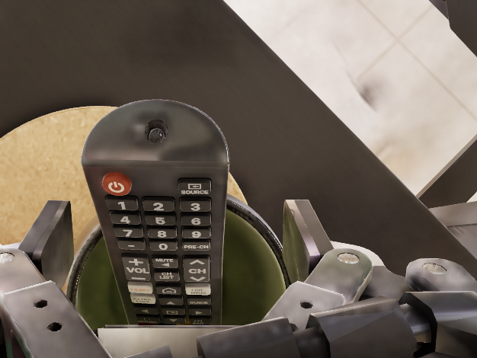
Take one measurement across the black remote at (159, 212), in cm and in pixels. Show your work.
Physical size ≈ 4.3 cm
Edge pixels: (96, 212), (225, 212)
Size in pixels = 225 − 96 = 129 px
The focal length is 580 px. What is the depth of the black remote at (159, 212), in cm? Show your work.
Depth = focal length × physical size / size in pixels = 580 × 4.3 / 129 = 19.3 cm
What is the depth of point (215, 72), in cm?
35.7
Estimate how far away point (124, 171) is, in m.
0.173
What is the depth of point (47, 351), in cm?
10.2
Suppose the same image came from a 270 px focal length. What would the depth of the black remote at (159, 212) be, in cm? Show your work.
Depth = focal length × physical size / size in pixels = 270 × 4.3 / 129 = 9.0 cm
